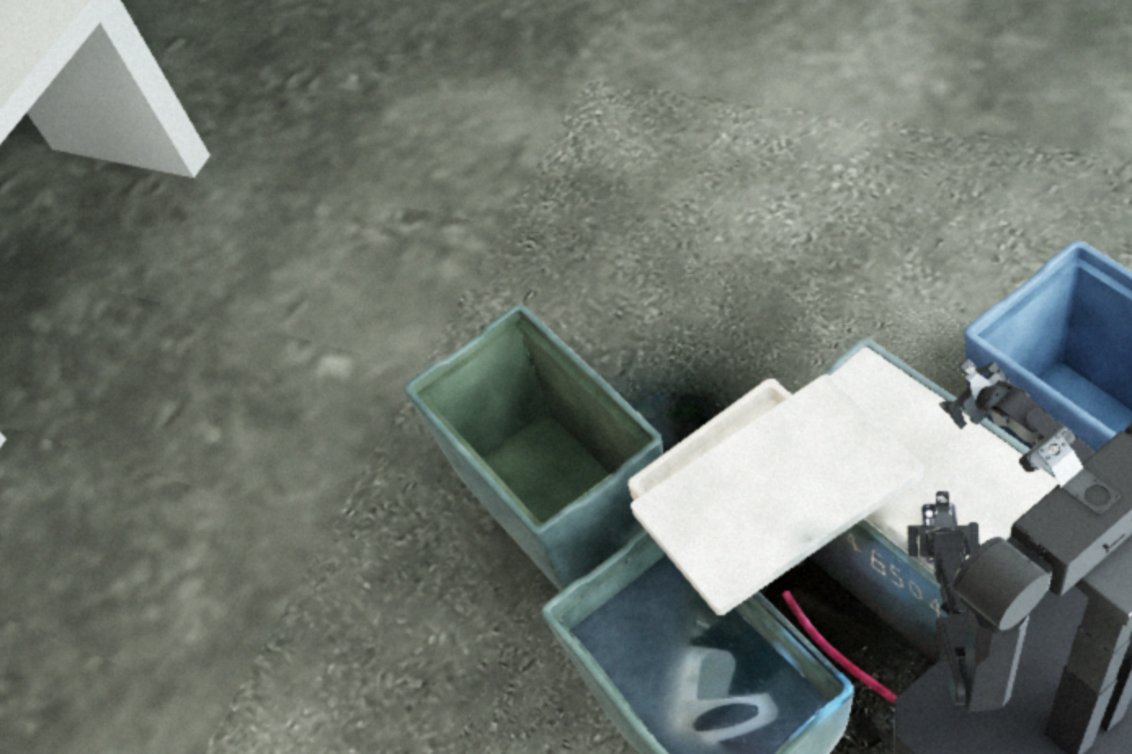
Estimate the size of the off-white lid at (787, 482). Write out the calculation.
Actual span ≈ 56.5 cm
Endpoints: (673, 561), (877, 421)
Apparent span = √((877 - 673)² + (561 - 421)²) = 247 px
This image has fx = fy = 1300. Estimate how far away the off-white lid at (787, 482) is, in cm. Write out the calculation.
Depth = focal length · actual span / apparent span = 1300 · 56.5 / 247 = 297.4 cm
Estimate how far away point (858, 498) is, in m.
2.840
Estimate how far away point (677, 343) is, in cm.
385.9
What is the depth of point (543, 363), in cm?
353.8
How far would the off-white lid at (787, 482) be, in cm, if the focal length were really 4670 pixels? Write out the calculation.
Depth = focal length · actual span / apparent span = 4670 · 56.5 / 247 = 1068.2 cm
